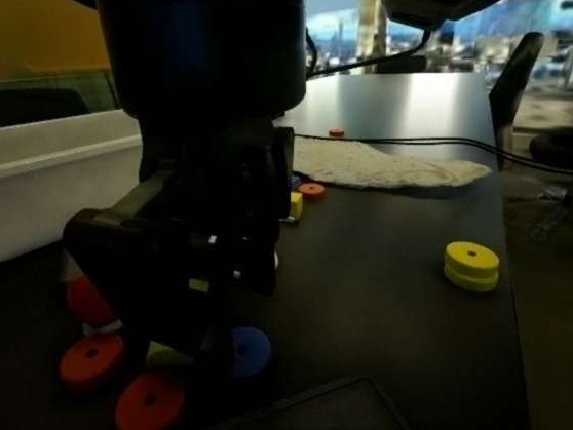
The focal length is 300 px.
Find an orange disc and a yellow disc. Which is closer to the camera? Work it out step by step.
Orange disc: pixel (150, 408), depth ~ 15.8 cm
Yellow disc: pixel (489, 286), depth ~ 23.1 cm
Depths: 15.8 < 23.1
Closer: orange disc
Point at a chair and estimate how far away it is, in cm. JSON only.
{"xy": [546, 223], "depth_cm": 147.8}
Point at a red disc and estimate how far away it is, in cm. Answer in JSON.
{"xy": [80, 364], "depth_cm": 18.4}
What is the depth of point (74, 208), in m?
0.34
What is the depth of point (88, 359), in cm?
18.7
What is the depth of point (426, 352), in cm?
19.1
